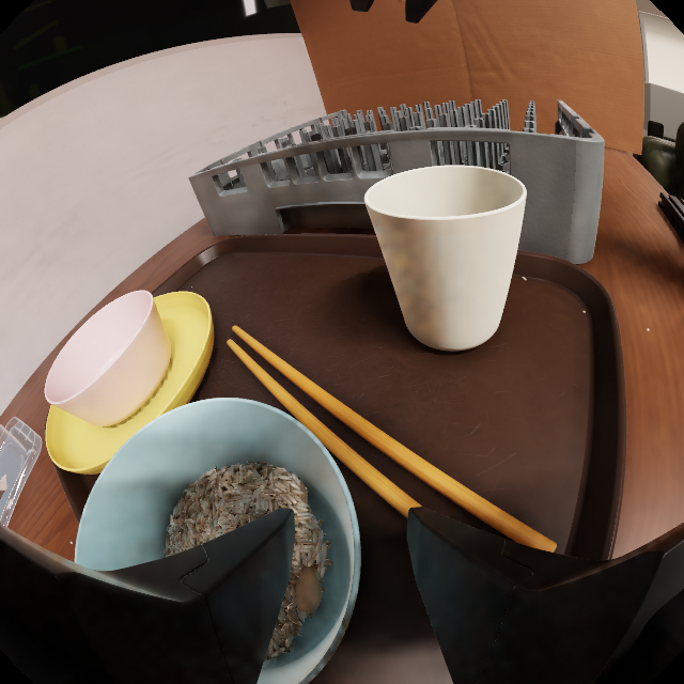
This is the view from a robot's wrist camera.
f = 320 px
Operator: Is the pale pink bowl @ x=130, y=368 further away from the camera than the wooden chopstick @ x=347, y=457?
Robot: yep
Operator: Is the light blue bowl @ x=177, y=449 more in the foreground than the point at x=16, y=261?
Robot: yep
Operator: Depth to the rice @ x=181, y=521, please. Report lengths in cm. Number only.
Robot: 12.1
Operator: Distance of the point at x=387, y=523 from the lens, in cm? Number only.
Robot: 11.4
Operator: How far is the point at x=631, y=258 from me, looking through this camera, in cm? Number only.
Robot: 18.7
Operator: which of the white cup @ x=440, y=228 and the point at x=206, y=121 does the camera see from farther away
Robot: point at x=206, y=121
